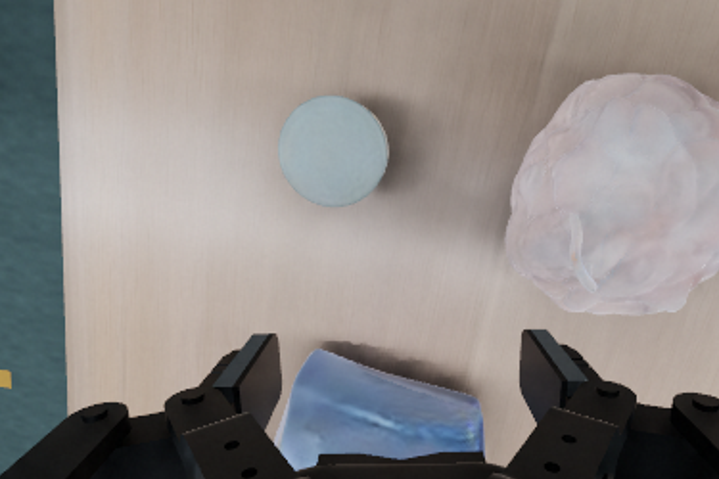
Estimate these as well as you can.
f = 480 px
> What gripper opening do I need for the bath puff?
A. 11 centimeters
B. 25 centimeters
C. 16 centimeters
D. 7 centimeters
A
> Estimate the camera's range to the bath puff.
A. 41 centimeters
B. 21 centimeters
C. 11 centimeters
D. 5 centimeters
B
